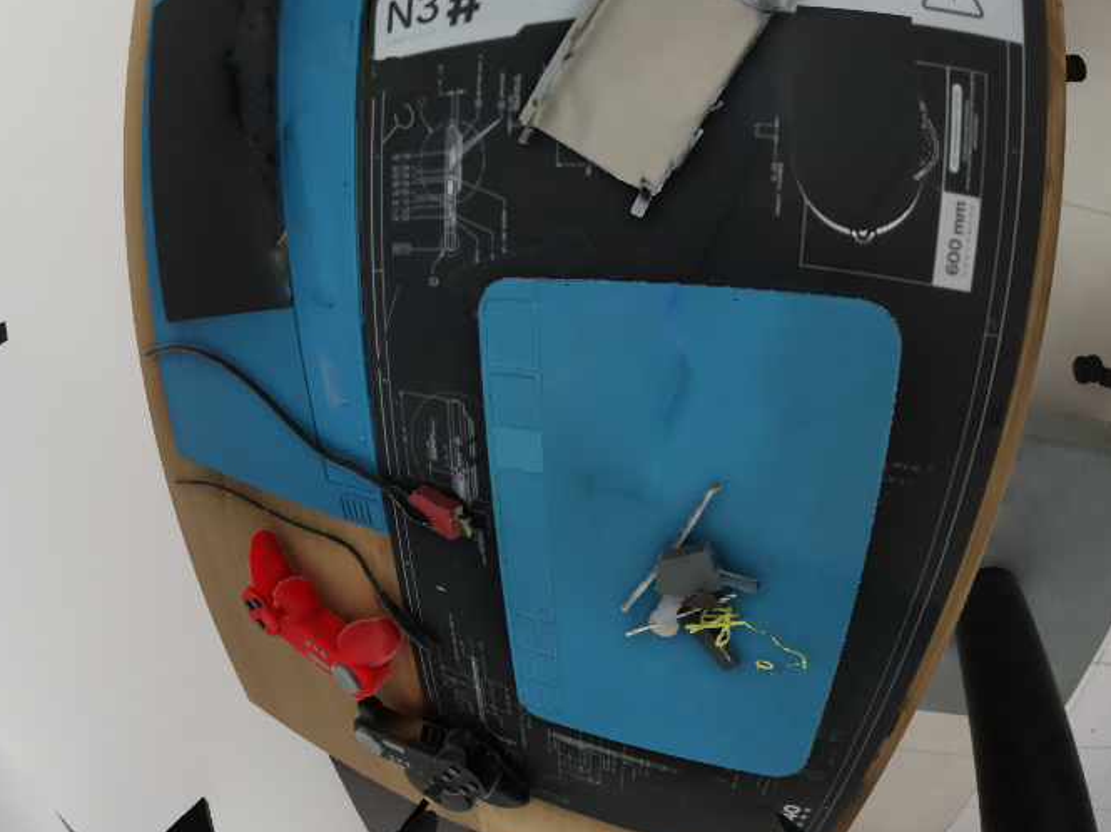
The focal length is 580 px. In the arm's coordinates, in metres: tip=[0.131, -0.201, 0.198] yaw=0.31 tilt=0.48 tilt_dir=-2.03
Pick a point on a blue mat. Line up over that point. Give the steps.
Blue mat: at (605, 393)
Where the gripper would land: (726, 526)
Gap right in the picture ≈ -0.062 m
Gap up in the picture ≈ 0.061 m
Picture right, in the arm's axes = (cos(yaw), sin(yaw)) = (cos(0.31), sin(0.31)) = (0.952, 0.305)
Picture up, in the arm's axes = (-sin(yaw), cos(yaw)) = (-0.305, 0.952)
Move = gap right · picture right + gap up · picture up = -0.062 · (0.952, 0.305) + 0.061 · (-0.305, 0.952) = (-0.078, 0.039) m
Target = tip + move = (0.131, -0.201) + (-0.078, 0.039) = (0.053, -0.162) m
Distance to move = √((-0.078)² + 0.039²) = 0.087 m
Lined up before moving (within 0.02 m)? 0.087 ≥ 0.02, so no
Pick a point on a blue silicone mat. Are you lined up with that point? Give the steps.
Blue silicone mat: at (318, 71)
Where the gripper would land: (726, 526)
Gap right in the picture ≈ -0.249 m
Gap up in the picture ≈ 0.248 m
Picture right, in the arm's axes = (cos(yaw), sin(yaw)) = (cos(0.31), sin(0.31)) = (0.952, 0.305)
Picture up, in the arm's axes = (-sin(yaw), cos(yaw)) = (-0.305, 0.952)
Move = gap right · picture right + gap up · picture up = -0.249 · (0.952, 0.305) + 0.248 · (-0.305, 0.952) = (-0.313, 0.160) m
Target = tip + move = (0.131, -0.201) + (-0.313, 0.160) = (-0.182, -0.041) m
Distance to move = √((-0.313)² + 0.160²) = 0.352 m
Lined up (within 0.02 m)? 0.352 ≥ 0.02, so no
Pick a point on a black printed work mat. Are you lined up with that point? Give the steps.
Black printed work mat: at (777, 224)
Where the gripper would land: (726, 526)
Gap right in the picture ≈ 0.014 m
Gap up in the picture ≈ 0.142 m
Picture right, in the arm's axes = (cos(yaw), sin(yaw)) = (cos(0.31), sin(0.31)) = (0.952, 0.305)
Picture up, in the arm's axes = (-sin(yaw), cos(yaw)) = (-0.305, 0.952)
Move = gap right · picture right + gap up · picture up = 0.014 · (0.952, 0.305) + 0.142 · (-0.305, 0.952) = (-0.030, 0.139) m
Target = tip + move = (0.131, -0.201) + (-0.030, 0.139) = (0.101, -0.062) m
Distance to move = √((-0.030)² + 0.139²) = 0.142 m
Lined up (within 0.02 m)? 0.142 ≥ 0.02, so no
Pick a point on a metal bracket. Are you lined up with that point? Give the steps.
Metal bracket: at (675, 42)
Where the gripper would land: (726, 526)
Gap right in the picture ≈ -0.029 m
Gap up in the picture ≈ 0.220 m
Picture right, in the arm's axes = (cos(yaw), sin(yaw)) = (cos(0.31), sin(0.31)) = (0.952, 0.305)
Picture up, in the arm's axes = (-sin(yaw), cos(yaw)) = (-0.305, 0.952)
Move = gap right · picture right + gap up · picture up = -0.029 · (0.952, 0.305) + 0.220 · (-0.305, 0.952) = (-0.095, 0.201) m
Target = tip + move = (0.131, -0.201) + (-0.095, 0.201) = (0.036, 0.000) m
Distance to move = √((-0.095)² + 0.201²) = 0.222 m
Lined up (within 0.02 m)? 0.222 ≥ 0.02, so no
